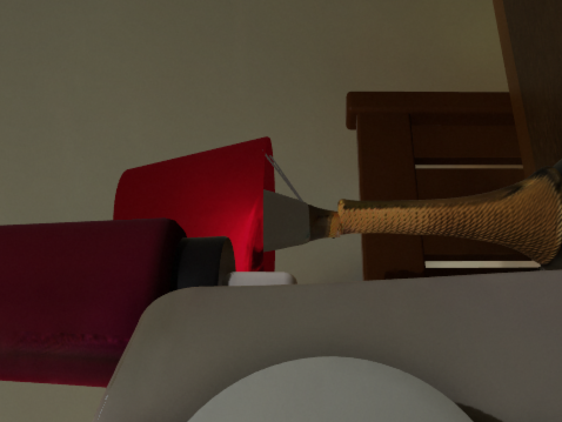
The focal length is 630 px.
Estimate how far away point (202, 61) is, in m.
1.653
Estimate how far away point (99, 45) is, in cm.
166.4
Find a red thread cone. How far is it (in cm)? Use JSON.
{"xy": [105, 269], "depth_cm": 16.9}
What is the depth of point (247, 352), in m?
0.140
